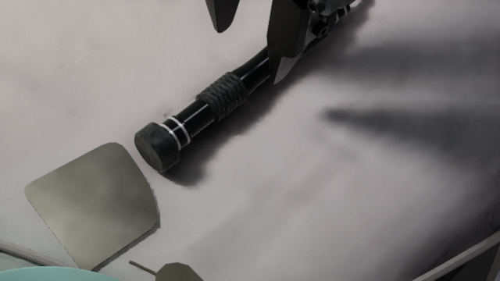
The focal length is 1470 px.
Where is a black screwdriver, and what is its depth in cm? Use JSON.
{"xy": [221, 102], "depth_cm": 53.0}
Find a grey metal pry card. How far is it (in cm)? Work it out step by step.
Position in the image: (92, 218)
Edge pixels: (52, 232), (141, 171)
Apparent size = sqrt((141 - 52)^2 + (232 - 171)^2) = 108 px
Physical size ≈ 3.9 cm
Distance from the camera = focal length * physical size / apparent size = 1470 * 3.9 / 108 = 53.1 cm
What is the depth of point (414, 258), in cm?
51.7
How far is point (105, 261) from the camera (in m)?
0.51
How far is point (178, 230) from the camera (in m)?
0.52
